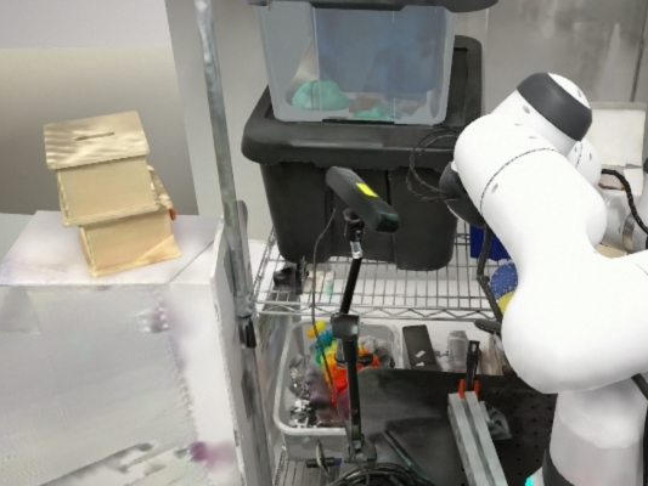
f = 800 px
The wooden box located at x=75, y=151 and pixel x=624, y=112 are 1.08 meters apart.
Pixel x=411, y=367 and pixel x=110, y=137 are 1.00 meters apart.
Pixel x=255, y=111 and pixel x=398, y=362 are 0.81 meters apart.
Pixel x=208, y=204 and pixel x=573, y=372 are 2.10 meters apart.
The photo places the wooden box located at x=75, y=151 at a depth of 1.35 meters.
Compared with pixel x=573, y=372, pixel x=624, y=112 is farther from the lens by 0.95 meters.
